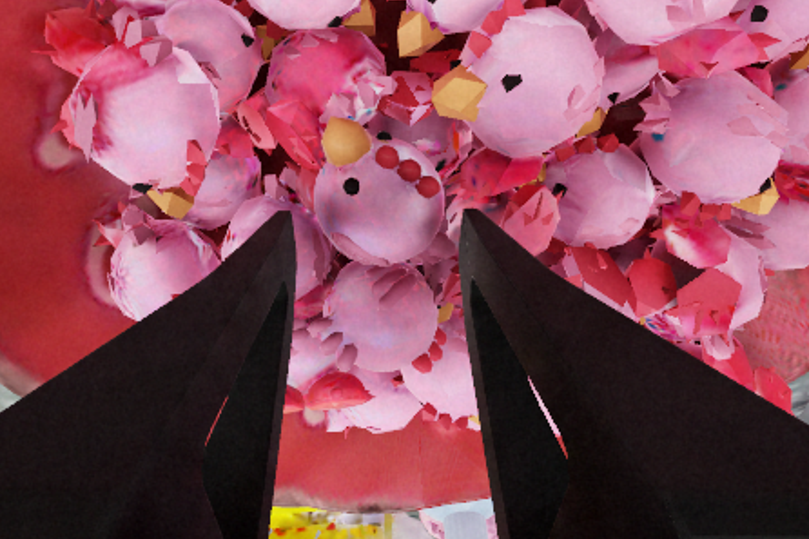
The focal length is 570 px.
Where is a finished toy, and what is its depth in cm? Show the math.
Position in the image: (369, 207)
Edges: (333, 245), (424, 154)
Size in pixels = √((424 - 333)² + (245 - 154)²) = 129 px
Actual size ≈ 2.7 cm
Distance = focal length × actual size / size in pixels = 570 × 2.7 / 129 = 11.9 cm
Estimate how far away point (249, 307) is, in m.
0.08
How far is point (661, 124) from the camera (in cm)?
12.1
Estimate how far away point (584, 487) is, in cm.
5.7
